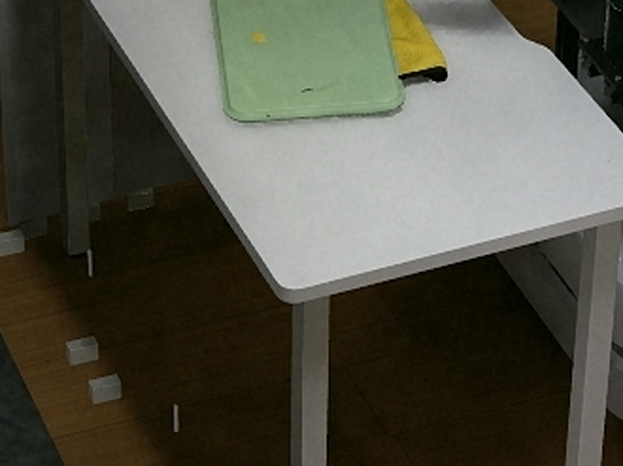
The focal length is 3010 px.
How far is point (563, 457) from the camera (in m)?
4.847
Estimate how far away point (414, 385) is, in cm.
499.6
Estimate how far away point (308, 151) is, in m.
4.276
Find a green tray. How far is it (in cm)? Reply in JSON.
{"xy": [344, 14], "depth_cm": 452.8}
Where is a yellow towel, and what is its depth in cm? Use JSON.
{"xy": [416, 46], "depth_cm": 445.8}
